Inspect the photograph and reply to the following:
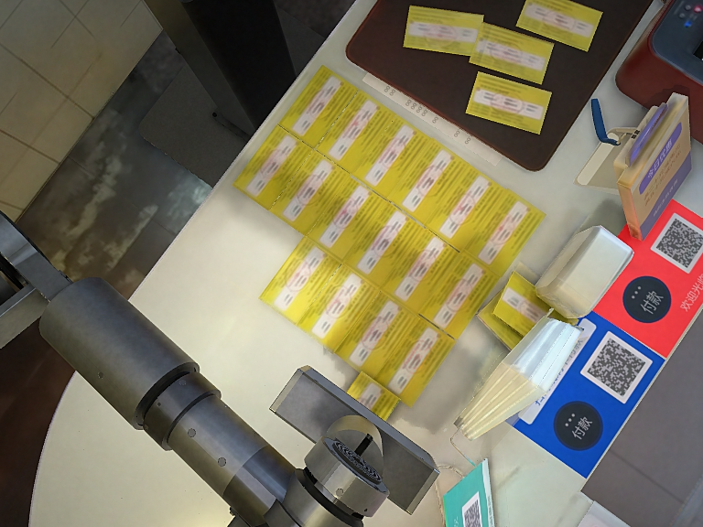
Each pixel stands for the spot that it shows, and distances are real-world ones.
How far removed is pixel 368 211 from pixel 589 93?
29.8 cm

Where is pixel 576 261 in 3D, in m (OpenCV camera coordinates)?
(0.228, -0.002, 0.651)

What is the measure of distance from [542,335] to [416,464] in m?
0.18

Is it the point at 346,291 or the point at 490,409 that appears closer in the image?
the point at 490,409

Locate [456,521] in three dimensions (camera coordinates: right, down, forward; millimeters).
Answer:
(96, 236, 588)

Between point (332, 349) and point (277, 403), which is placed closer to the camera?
point (277, 403)

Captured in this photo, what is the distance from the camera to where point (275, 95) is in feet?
4.69

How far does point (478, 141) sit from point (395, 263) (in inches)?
6.96

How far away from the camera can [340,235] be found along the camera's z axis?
75.2 cm

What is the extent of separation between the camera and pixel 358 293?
743mm

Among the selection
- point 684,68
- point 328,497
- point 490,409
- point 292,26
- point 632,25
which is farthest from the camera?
point 292,26

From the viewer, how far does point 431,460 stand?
1.919 feet

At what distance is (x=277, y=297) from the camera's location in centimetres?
74.6

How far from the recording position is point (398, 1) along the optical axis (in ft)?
2.57

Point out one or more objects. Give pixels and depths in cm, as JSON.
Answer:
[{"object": "yellow coupon", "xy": [361, 209], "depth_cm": 75.4}, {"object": "small white box", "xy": [587, 271], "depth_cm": 64.9}, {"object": "dark mouse mat", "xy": [400, 64], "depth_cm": 77.4}]

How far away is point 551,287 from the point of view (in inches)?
25.83

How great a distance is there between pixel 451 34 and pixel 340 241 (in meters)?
0.29

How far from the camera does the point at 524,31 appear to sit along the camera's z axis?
2.535 feet
